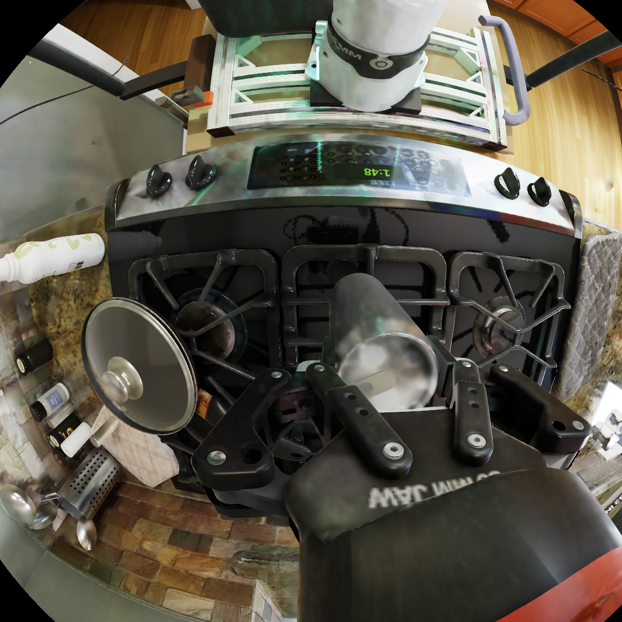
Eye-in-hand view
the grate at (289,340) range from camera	0.333 m
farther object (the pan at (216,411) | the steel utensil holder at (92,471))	the steel utensil holder
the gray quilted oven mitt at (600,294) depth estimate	0.311 m
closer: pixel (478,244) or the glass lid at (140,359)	the glass lid at (140,359)
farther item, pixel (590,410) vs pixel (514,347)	pixel (590,410)
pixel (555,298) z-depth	0.323 m
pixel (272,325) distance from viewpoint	0.355 m
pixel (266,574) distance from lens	0.328 m
